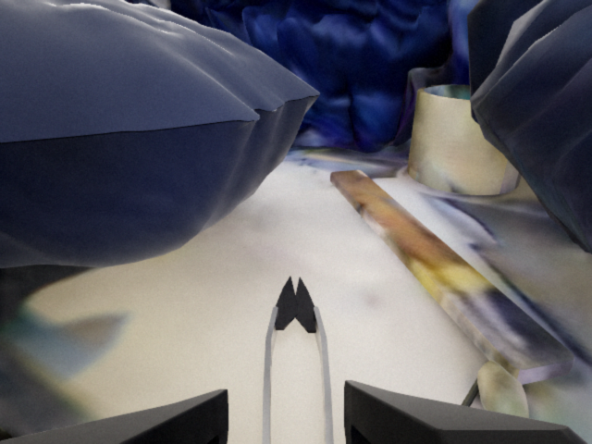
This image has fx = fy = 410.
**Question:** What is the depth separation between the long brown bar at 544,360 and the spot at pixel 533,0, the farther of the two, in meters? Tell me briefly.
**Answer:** by 0.051 metres

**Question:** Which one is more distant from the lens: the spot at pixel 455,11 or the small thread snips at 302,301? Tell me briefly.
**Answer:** Looks like the spot at pixel 455,11.

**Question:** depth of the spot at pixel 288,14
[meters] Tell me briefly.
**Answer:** That's 0.353 metres.

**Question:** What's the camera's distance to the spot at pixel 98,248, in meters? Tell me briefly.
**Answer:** 0.148 metres from the camera.

